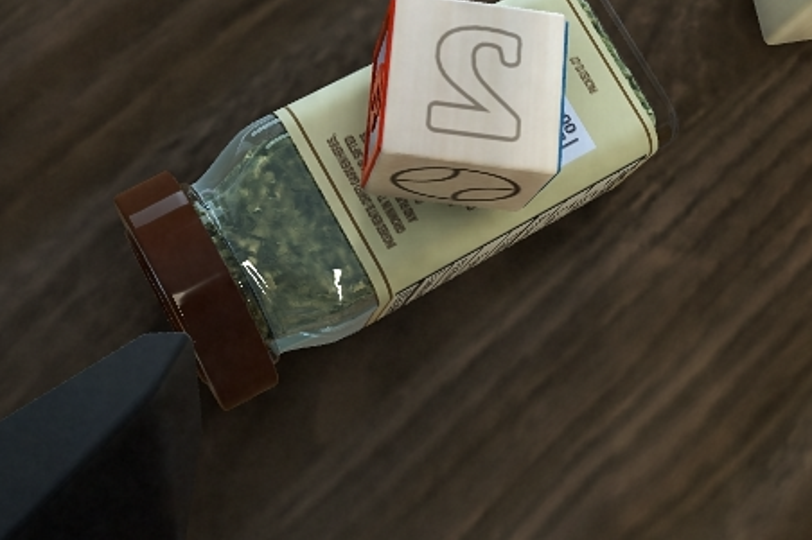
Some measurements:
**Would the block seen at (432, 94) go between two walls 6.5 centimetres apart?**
Yes

